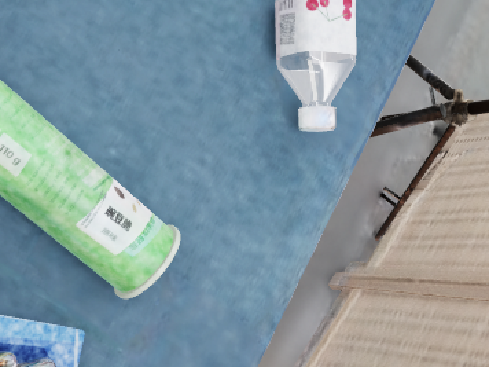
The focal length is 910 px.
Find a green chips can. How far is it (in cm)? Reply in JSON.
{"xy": [138, 239], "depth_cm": 68.7}
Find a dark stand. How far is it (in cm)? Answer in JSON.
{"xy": [445, 112], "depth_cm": 141.6}
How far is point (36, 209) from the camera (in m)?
0.661
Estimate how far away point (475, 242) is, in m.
1.618
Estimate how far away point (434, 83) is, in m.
1.452
